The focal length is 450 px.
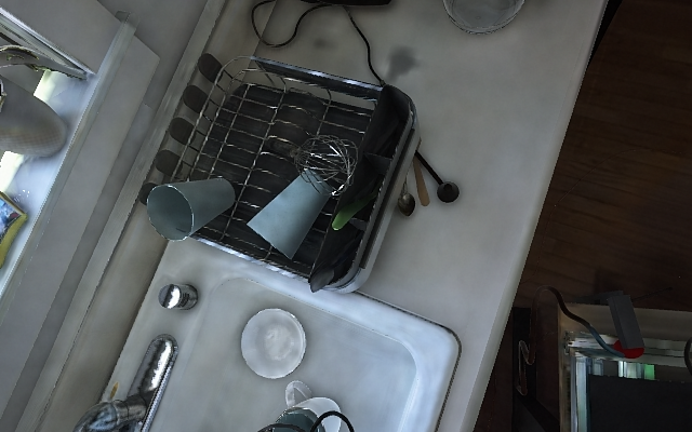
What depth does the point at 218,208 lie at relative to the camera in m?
0.723

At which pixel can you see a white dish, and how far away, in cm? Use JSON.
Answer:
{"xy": [274, 341], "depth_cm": 93.5}

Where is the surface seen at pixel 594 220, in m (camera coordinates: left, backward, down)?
(-0.851, -1.528, 0.017)

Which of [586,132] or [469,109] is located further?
[586,132]

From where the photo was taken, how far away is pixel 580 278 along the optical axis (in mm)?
1499

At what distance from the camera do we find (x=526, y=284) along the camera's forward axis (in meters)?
1.533

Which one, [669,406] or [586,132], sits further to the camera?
[586,132]

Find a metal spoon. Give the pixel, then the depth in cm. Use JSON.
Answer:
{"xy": [409, 199], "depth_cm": 75.5}

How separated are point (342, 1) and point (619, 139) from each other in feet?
3.976

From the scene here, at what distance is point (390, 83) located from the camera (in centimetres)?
81.4

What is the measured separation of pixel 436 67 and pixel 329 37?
220 mm

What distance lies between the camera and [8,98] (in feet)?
1.701

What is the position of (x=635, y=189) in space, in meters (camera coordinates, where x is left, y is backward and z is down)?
(-0.988, -1.521, -0.090)

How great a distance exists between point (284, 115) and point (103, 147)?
306mm

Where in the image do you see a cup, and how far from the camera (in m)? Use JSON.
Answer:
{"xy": [189, 200], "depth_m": 0.651}

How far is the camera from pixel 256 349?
0.933 meters

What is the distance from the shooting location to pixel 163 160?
737 mm

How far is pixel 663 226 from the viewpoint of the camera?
1.477 m

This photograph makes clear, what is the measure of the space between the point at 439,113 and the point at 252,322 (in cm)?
55.4

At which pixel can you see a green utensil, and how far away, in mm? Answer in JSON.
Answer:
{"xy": [347, 215], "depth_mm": 620}

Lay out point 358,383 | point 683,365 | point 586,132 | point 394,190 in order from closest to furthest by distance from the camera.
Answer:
point 394,190
point 683,365
point 358,383
point 586,132
